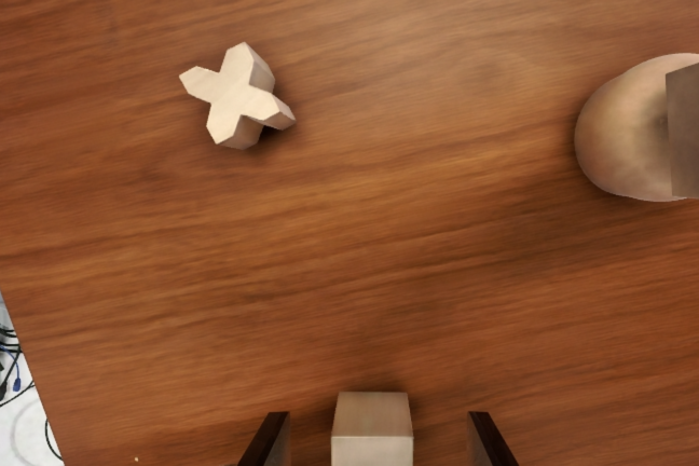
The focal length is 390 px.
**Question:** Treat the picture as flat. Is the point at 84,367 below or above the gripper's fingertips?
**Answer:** Above.

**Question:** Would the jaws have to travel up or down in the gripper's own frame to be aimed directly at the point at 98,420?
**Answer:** Down.

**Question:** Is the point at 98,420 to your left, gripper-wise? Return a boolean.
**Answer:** True

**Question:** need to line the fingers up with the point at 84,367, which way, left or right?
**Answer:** Left.

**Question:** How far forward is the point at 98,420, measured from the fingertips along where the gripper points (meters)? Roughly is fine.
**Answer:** 0.03 m.

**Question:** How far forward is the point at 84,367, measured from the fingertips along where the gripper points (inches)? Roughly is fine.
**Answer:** 1 in.

